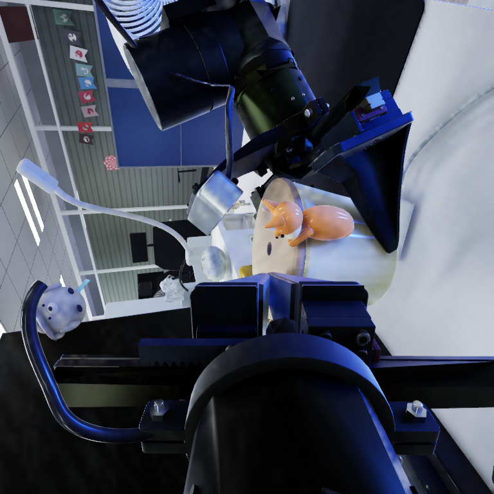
Q1. Where along the depth axis is the spot at pixel (x=292, y=80), counting from the camera in cm?
A1. 22.8 cm

Q2. Approach-axis distance from fingertips to the cable located at (x=469, y=101), please. Answer in cm.
A2. 8.4 cm

Q3. Tell me how much farther the gripper must advance to line up with the spot at pixel (x=83, y=330). Answer in cm.
A3. 23.3 cm

Q4. Left of the end effector or right of it, where's the cable located at (x=469, y=101)?
A4. Right

Q5. how far do I still have to push forward to be even with the spot at pixel (x=462, y=81)
Answer in cm.
A5. 11.1 cm

Q6. For a straight-on approach to the spot at pixel (x=292, y=80), what lateral and vertical repositioning does the gripper need first in cm?
A6. Right by 2.0 cm / up by 11.9 cm

Q7. how do i move the hand so it points straight at the spot at pixel (x=462, y=81), left/right and up/down
Answer in cm.
A7. Right by 16.4 cm / up by 12.4 cm

